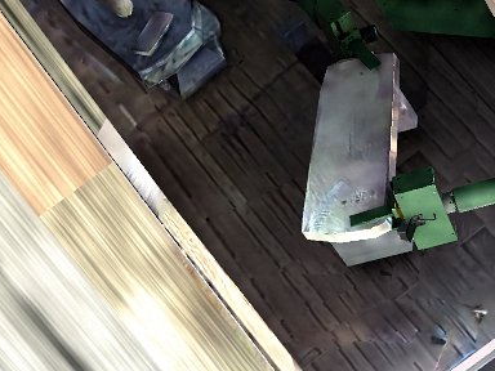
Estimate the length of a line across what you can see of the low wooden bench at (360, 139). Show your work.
True span ≈ 37.1 cm
Edge pixels: (356, 264), (363, 63)
Span in pixels = sqrt((363 - 356)^2 + (264 - 63)^2) = 201 px
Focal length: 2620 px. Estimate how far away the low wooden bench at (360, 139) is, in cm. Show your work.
Distance from the camera = focal length * true span / span in pixels = 2620 * 37.1 / 201 = 483.6 cm
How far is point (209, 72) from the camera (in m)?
5.12
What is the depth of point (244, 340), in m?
4.15
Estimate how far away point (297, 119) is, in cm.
495.1
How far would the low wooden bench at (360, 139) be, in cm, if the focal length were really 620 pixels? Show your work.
Distance from the camera = focal length * true span / span in pixels = 620 * 37.1 / 201 = 114.4 cm
